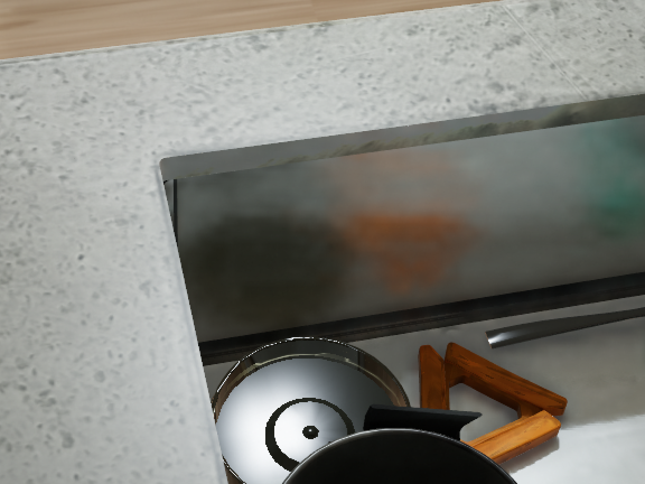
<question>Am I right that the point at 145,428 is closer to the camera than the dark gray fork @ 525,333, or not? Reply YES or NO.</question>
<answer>YES</answer>
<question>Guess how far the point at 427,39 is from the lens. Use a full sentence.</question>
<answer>Seen from the camera, the point at 427,39 lies at a depth of 696 mm.</answer>
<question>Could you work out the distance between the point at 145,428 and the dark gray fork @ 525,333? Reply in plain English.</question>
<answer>Straight-line distance, the point at 145,428 to the dark gray fork @ 525,333: 296 mm.</answer>
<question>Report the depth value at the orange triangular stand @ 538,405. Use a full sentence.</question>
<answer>The depth of the orange triangular stand @ 538,405 is 724 mm.</answer>
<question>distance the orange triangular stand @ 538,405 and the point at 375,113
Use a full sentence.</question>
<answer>The actual distance between the orange triangular stand @ 538,405 and the point at 375,113 is close to 189 mm.</answer>
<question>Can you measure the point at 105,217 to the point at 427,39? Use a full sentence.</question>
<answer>The distance separating the point at 105,217 and the point at 427,39 is roughly 202 mm.</answer>
